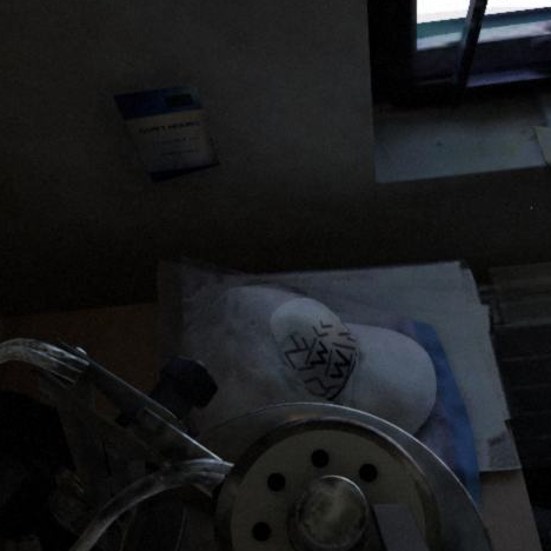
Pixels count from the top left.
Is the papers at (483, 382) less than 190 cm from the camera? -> Yes.
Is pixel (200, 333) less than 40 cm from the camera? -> No.
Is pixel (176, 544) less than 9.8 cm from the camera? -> No.
